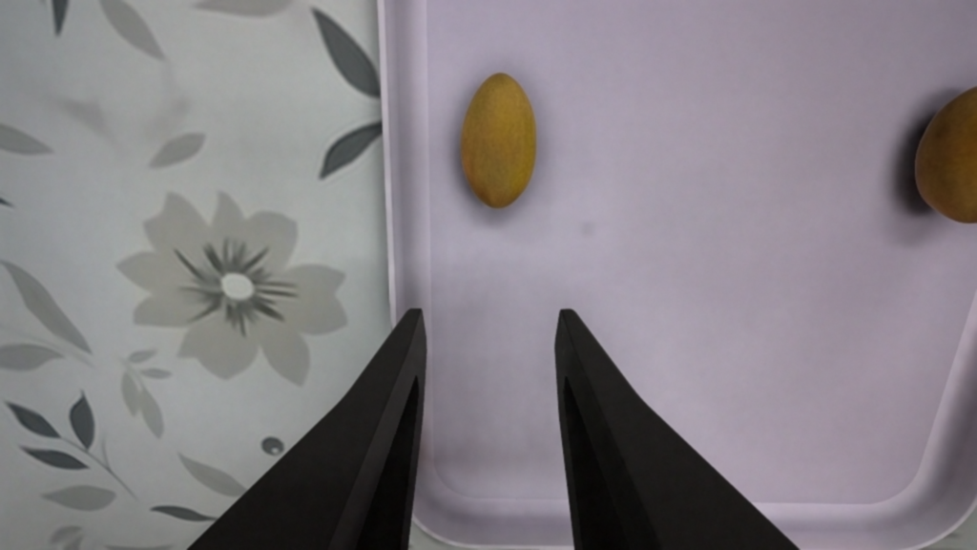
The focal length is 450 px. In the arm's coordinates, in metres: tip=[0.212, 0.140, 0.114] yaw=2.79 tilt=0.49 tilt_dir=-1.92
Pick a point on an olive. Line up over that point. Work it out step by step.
Olive: pixel (499, 113)
Where the gripper would land: (490, 269)
Offset right in the picture ≈ 0.003 m
Offset up in the picture ≈ 0.050 m
Picture right, in the arm's axes = (cos(yaw), sin(yaw)) = (cos(2.79), sin(2.79)) = (-0.939, 0.344)
Picture up, in the arm's axes = (-sin(yaw), cos(yaw)) = (-0.344, -0.939)
Move = offset right * picture right + offset up * picture up = 0.003 * (-0.939, 0.344) + 0.050 * (-0.344, -0.939) = (-0.020, -0.046) m
Goal = tip + move = (0.212, 0.140) + (-0.020, -0.046) = (0.192, 0.094) m
Length of the move = sqrt((-0.020)^2 + (-0.046)^2) = 0.050 m
Already lined up (within 0.02 m)? 0.050 >= 0.02, so no
